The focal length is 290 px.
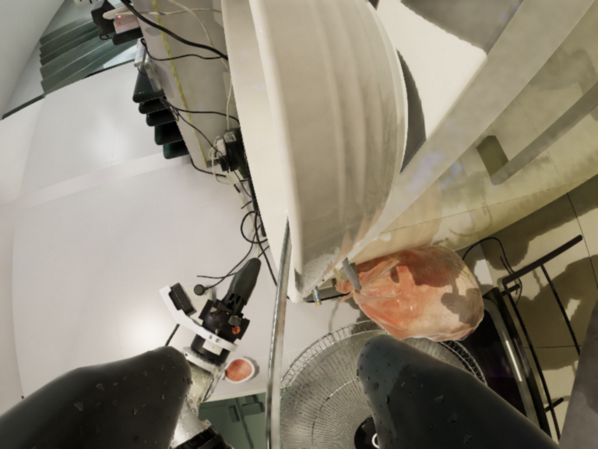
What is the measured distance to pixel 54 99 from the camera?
1.19 m

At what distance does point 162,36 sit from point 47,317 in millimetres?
1112

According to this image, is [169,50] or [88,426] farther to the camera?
[169,50]

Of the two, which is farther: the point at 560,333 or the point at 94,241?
the point at 94,241

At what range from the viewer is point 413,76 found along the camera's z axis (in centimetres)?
10.2

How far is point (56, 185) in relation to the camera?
3.350ft

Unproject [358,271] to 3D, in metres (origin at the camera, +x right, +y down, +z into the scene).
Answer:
(0.117, 0.093, 0.562)

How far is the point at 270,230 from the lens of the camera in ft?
0.61

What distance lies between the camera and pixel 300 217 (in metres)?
0.06

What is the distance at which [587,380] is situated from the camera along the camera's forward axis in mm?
169

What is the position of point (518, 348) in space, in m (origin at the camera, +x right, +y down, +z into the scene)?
(0.480, 0.271, 0.471)

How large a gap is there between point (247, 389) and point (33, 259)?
1064 millimetres

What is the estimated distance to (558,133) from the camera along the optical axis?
4.24 inches

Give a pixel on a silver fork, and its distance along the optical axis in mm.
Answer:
[277,327], 60 mm

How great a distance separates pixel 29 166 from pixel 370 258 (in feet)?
5.43

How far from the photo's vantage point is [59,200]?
1.00 metres

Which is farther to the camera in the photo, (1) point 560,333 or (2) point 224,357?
(1) point 560,333

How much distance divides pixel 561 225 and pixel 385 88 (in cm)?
100.0
